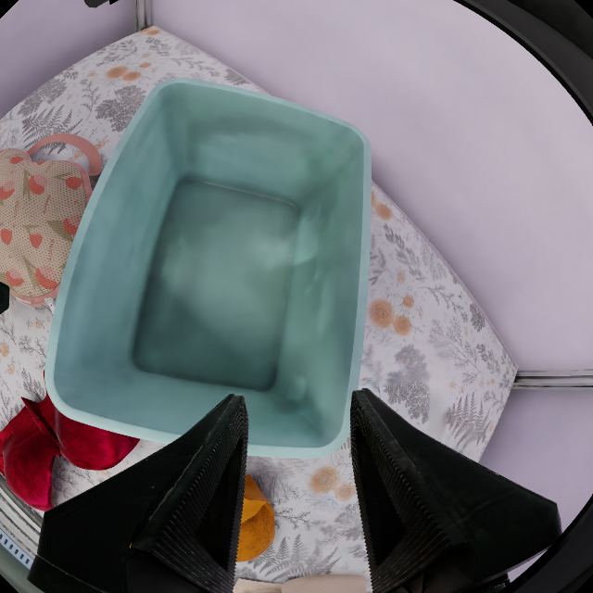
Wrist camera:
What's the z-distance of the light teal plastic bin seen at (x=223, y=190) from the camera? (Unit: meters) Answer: The distance from the camera to the light teal plastic bin seen at (x=223, y=190) is 0.331 meters.
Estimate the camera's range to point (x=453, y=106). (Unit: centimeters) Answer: From where the picture was taken, point (x=453, y=106) is about 24.6 centimeters away.
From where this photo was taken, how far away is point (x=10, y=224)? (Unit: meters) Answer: Looking through the camera, point (x=10, y=224) is about 0.188 meters away.
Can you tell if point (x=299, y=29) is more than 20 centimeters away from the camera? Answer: Yes.
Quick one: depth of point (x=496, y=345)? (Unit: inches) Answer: Measured from the camera, point (x=496, y=345) is 17.7 inches away.
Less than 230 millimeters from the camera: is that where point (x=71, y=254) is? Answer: Yes.
